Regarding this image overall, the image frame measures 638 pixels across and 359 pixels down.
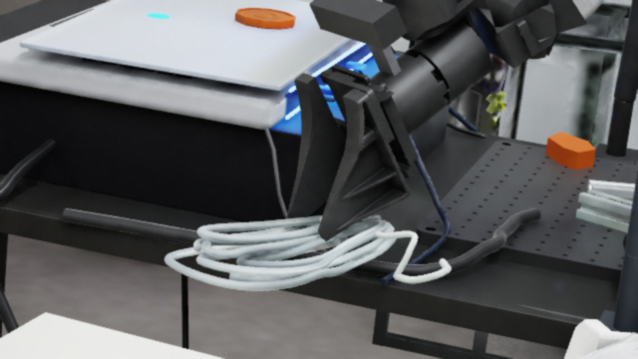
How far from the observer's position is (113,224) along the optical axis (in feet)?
5.563

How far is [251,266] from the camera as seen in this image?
1.487 m

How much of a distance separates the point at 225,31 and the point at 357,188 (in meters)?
0.422

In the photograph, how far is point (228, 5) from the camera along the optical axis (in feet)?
6.642

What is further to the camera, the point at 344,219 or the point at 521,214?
the point at 521,214

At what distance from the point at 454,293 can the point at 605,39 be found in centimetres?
172.0

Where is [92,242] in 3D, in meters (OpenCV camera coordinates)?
(-0.205, 0.057, 1.713)

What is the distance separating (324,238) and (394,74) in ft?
0.478

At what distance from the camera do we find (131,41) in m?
1.808

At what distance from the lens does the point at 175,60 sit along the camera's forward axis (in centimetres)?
175.2

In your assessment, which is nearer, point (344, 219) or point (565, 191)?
point (344, 219)

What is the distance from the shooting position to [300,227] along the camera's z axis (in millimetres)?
1585

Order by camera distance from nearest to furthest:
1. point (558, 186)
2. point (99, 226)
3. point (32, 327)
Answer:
point (32, 327), point (99, 226), point (558, 186)

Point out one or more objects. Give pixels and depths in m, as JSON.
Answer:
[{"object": "coiled grey cable", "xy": [261, 263], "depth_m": 1.485}, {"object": "orange round cap", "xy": [250, 15], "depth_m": 1.948}]

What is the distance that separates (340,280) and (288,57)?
0.267 metres

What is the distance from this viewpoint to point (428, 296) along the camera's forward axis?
5.351ft

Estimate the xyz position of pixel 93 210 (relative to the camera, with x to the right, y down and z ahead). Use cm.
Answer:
(-20.8, 2.9, 174.9)

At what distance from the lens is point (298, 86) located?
1.554m
